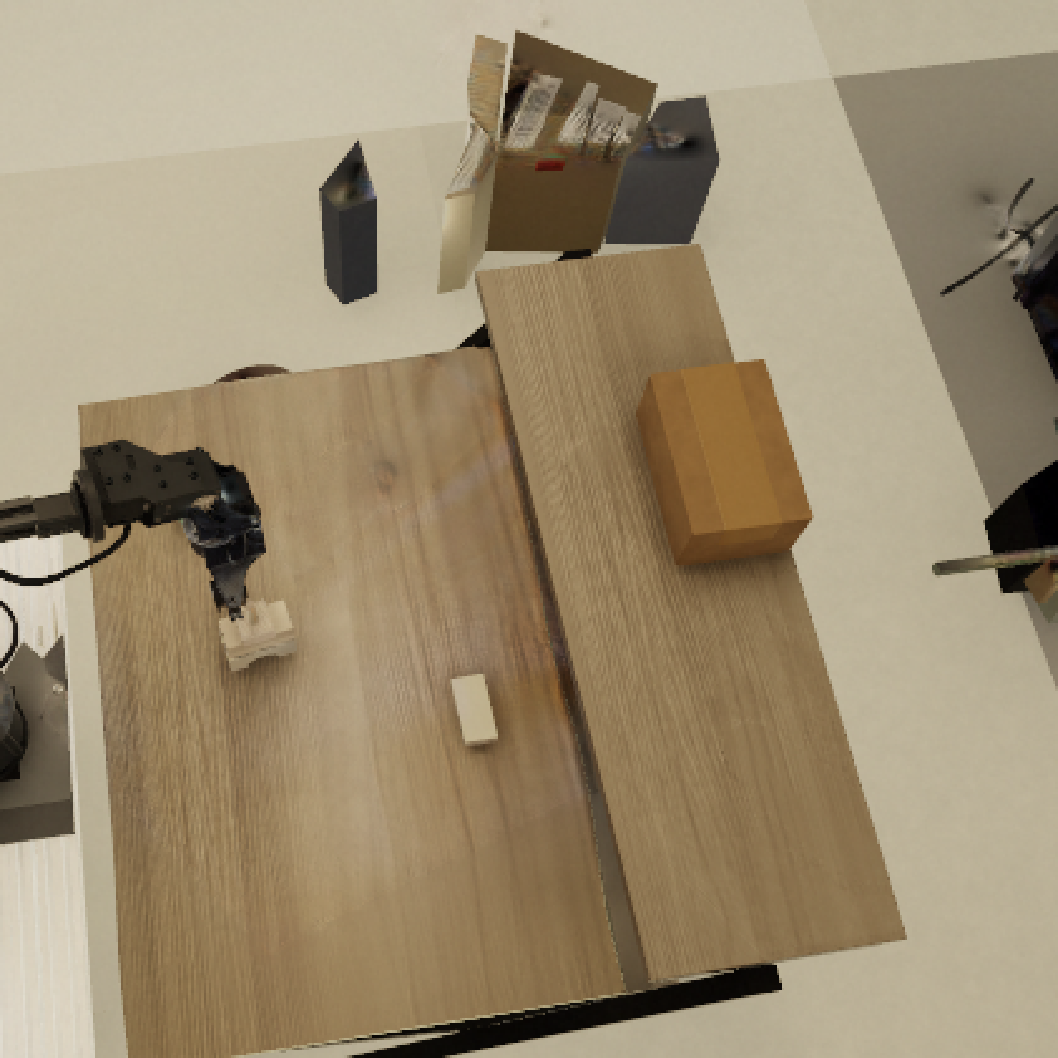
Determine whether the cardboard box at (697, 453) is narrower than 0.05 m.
No
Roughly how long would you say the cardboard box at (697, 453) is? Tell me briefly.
Looks like 0.161 m.
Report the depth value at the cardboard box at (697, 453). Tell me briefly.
1.004 m from the camera.
